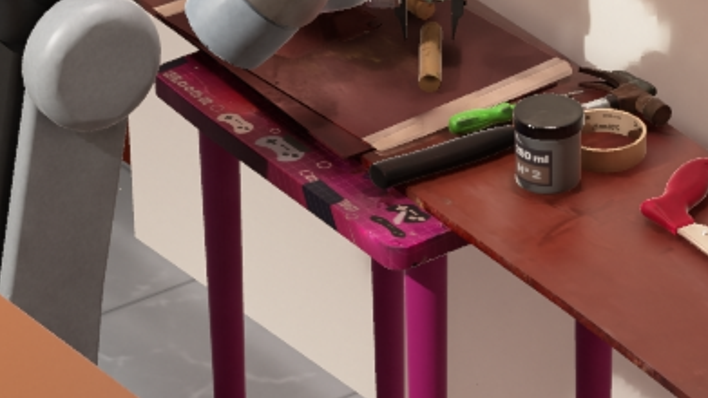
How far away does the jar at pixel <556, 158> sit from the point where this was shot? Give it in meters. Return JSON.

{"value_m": 4.25}

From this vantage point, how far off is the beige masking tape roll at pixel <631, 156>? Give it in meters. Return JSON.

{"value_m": 4.32}

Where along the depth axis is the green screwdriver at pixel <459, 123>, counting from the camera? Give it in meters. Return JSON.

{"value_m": 4.37}

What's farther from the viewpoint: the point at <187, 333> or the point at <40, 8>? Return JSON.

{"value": "point at <187, 333>"}

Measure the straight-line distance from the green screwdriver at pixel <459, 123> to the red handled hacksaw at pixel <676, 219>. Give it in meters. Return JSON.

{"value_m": 0.29}

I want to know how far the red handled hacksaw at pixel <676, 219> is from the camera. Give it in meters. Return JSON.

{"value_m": 4.20}

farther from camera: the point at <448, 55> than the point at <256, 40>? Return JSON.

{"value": true}

